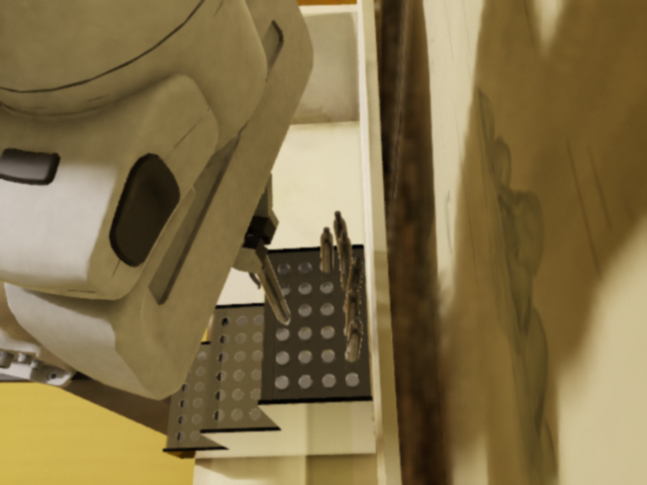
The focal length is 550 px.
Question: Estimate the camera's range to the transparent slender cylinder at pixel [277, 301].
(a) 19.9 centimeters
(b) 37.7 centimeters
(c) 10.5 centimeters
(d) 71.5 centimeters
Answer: (b)

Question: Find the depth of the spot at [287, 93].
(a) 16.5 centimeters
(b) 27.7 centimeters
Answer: (b)

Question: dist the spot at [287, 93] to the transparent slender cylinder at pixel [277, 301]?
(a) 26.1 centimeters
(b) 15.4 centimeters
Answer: (b)

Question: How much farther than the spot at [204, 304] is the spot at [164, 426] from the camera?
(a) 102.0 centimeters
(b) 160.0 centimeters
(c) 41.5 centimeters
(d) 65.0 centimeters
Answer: (a)

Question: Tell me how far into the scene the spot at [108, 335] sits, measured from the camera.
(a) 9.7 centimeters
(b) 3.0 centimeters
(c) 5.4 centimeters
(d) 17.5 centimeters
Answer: (d)

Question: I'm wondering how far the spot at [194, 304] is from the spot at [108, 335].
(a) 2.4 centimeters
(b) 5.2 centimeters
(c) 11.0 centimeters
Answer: (b)

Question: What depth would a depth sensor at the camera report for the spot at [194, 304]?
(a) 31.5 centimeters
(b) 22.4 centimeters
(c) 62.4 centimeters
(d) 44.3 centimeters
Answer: (b)

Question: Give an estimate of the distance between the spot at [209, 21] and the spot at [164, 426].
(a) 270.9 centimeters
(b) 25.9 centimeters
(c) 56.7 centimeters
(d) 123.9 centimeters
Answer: (d)

